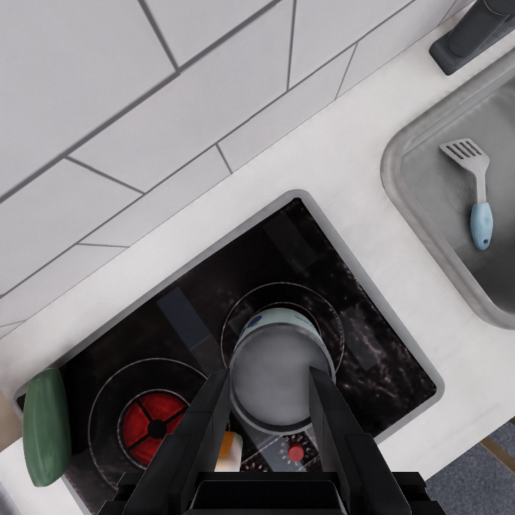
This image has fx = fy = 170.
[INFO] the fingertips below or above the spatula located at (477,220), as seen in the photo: Below.
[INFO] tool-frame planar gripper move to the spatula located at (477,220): 22.0 cm to the right, 11.2 cm up.
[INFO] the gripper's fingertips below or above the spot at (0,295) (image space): Below.
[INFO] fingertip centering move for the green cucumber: 15.3 cm to the left, 3.1 cm down.
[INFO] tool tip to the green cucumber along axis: 1.4 cm.
